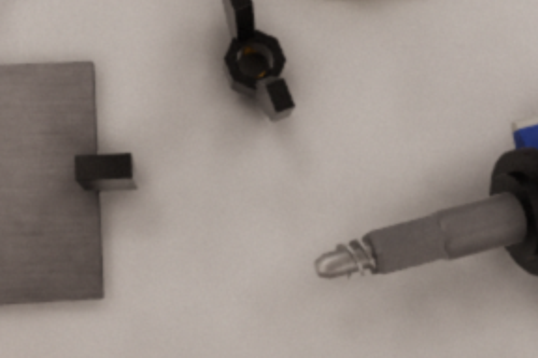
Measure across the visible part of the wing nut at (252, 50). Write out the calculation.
True span: about 2.5 cm
Opposite edges: (222, 64), (278, 40)
Span in the image = sqrt((278 - 222)^2 + (64 - 40)^2) = 61 px
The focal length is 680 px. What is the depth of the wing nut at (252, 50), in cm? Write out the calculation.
Depth = focal length * true span / span in the image = 680 * 2.5 / 61 = 27.9 cm
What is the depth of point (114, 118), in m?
0.289
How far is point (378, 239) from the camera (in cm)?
24.9
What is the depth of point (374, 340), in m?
0.286
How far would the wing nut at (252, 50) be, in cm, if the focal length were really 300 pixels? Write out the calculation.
Depth = focal length * true span / span in the image = 300 * 2.5 / 61 = 12.3 cm
